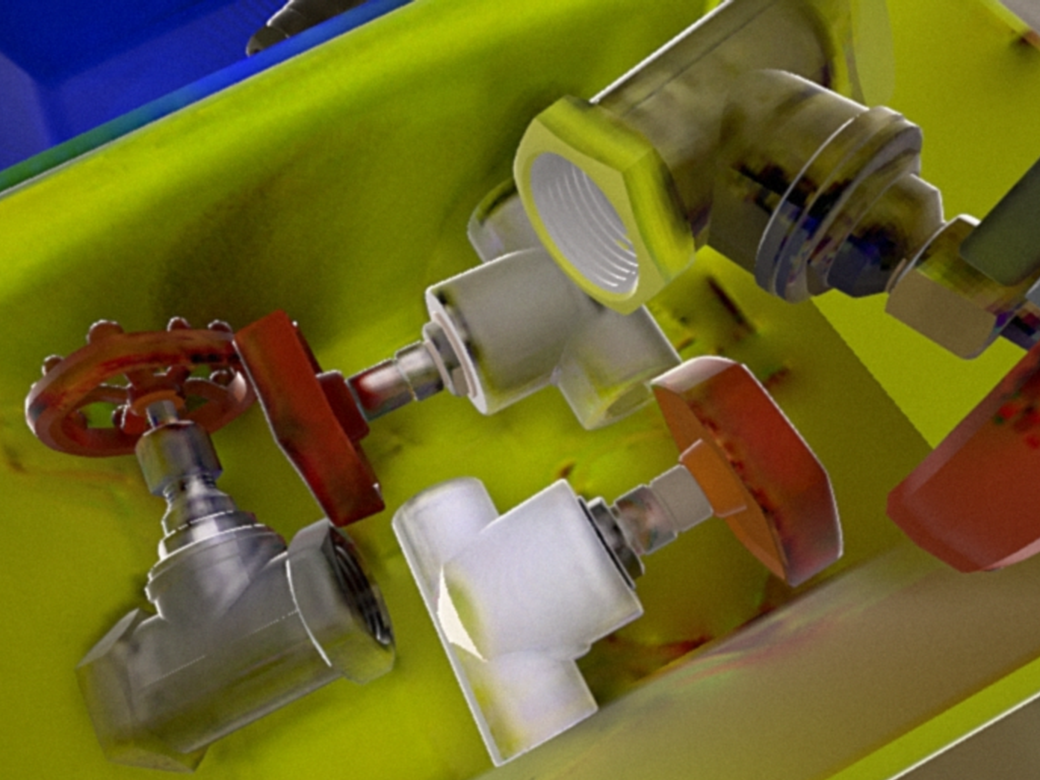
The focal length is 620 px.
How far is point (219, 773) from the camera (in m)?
0.157
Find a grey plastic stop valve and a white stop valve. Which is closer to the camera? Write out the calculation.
Grey plastic stop valve: pixel (502, 318), depth ≈ 16.0 cm
White stop valve: pixel (520, 644), depth ≈ 13.9 cm
Comparison: 13.9 < 16.0
Answer: white stop valve
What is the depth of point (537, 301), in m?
0.162
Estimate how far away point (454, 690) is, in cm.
16.9
